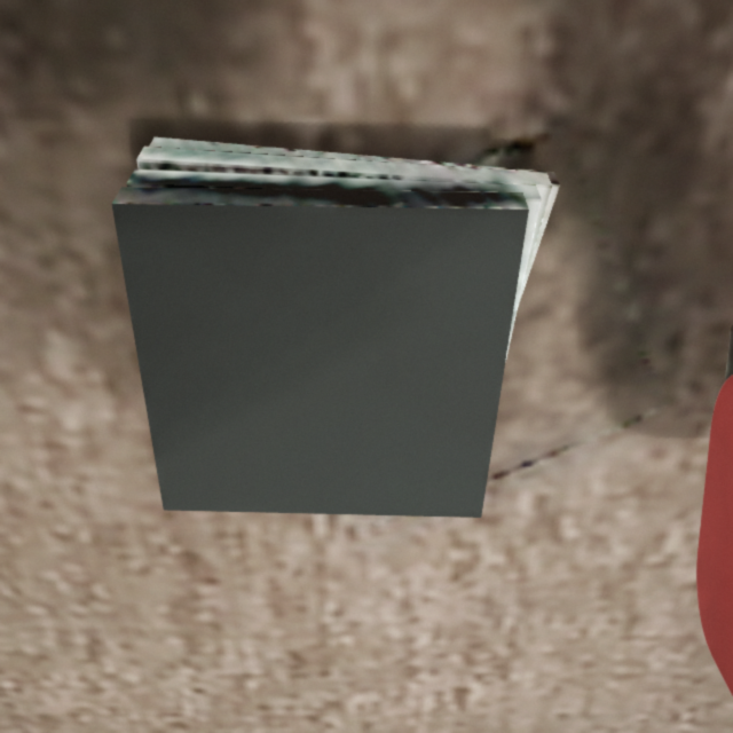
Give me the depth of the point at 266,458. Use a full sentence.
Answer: Looking through the camera, the point at 266,458 is about 112 mm away.
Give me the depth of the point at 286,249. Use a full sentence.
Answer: Looking through the camera, the point at 286,249 is about 93 mm away.
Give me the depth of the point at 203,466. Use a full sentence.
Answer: Looking through the camera, the point at 203,466 is about 113 mm away.
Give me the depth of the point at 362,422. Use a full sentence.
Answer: Looking through the camera, the point at 362,422 is about 108 mm away.
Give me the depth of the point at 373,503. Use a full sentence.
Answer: Looking through the camera, the point at 373,503 is about 117 mm away.
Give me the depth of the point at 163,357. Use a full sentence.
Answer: Looking through the camera, the point at 163,357 is about 102 mm away.
